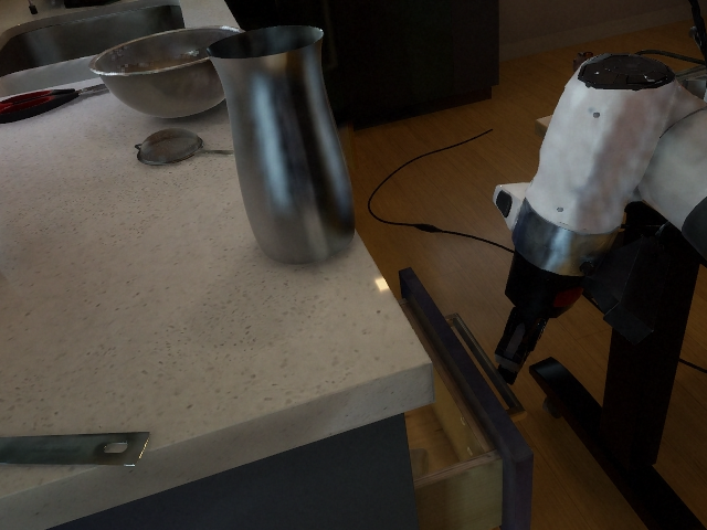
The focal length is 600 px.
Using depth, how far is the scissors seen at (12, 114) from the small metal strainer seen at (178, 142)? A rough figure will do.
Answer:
35 centimetres.
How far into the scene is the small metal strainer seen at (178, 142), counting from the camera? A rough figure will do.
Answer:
67 centimetres.
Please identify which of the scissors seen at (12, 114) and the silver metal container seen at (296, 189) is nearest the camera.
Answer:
The silver metal container.
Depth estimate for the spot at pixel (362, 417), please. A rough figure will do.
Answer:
37 centimetres.
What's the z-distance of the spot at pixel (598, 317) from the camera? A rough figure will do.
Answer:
169 centimetres.
